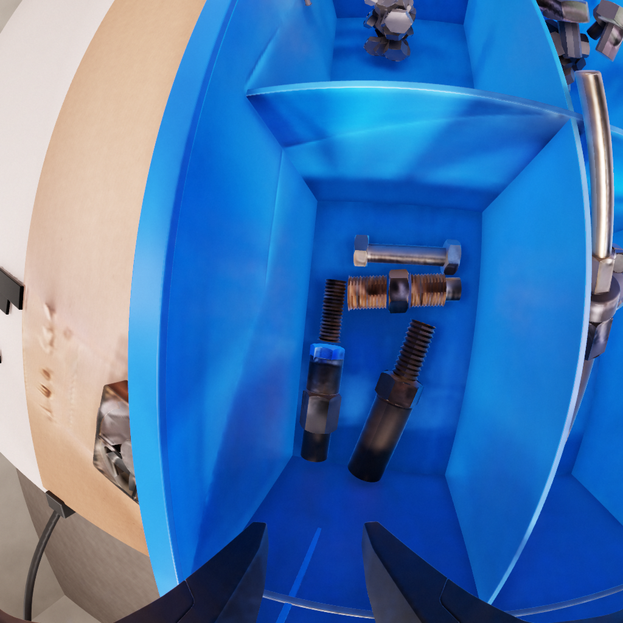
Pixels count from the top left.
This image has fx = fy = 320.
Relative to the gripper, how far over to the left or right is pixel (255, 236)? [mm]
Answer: 21 mm to the left.
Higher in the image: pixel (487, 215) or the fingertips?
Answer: Pixel (487, 215).
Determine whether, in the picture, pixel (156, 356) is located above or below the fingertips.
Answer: Above.
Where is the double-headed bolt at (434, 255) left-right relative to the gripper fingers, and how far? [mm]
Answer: 66 mm to the right.
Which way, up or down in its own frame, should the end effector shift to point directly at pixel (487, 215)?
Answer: Up.
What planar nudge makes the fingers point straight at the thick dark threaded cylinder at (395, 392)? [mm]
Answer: 43 mm to the right, 22 mm up.
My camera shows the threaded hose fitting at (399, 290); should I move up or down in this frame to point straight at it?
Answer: Up.
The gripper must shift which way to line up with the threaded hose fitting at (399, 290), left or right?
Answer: Right.
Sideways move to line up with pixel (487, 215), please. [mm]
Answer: 101 mm to the right.
